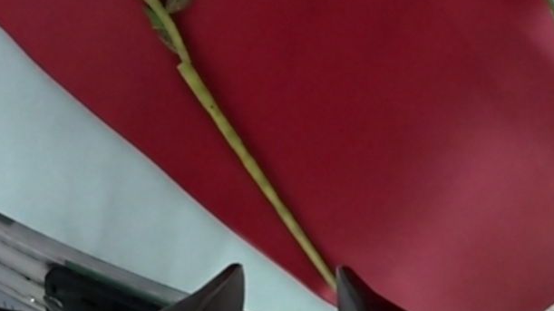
the spot at pixel <417, 240> distance from fingertips:
14.6 centimetres
the spot at pixel <185, 228> distance from fingertips:
12.9 centimetres
